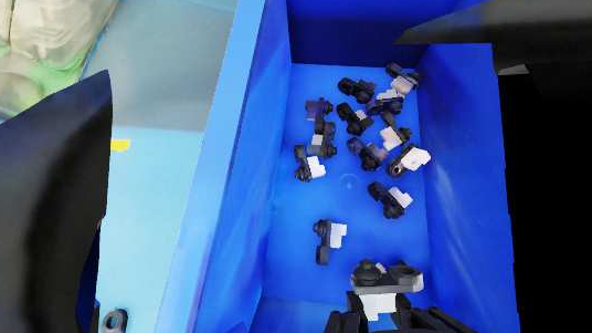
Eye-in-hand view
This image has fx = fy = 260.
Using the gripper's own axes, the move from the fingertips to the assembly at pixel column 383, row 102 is 48 mm to the right, 173 mm up and 117 mm forward.
